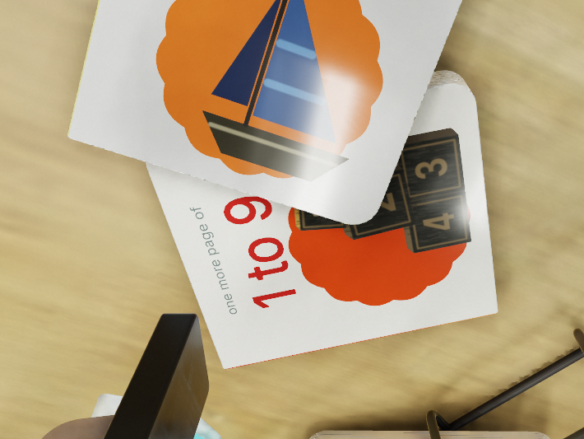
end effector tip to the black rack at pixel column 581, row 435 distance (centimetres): 10.0
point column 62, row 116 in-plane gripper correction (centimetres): left by 10.1 / up by 2.2
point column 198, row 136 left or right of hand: left
